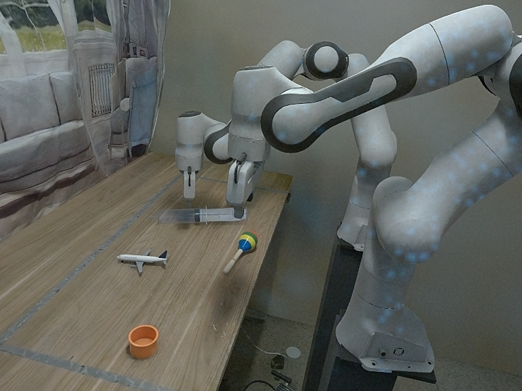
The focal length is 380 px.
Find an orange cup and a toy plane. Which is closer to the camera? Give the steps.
Orange cup: pixel (138, 342), depth ≈ 82.8 cm
Toy plane: pixel (133, 258), depth ≈ 107.1 cm
Depths: 82.8 < 107.1
Closer: orange cup
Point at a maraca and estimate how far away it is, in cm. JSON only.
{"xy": [251, 239], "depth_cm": 118.0}
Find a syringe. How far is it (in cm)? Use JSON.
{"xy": [164, 214], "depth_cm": 127.6}
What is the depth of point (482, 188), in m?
0.673
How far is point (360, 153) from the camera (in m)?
1.156
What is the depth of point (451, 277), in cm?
187.3
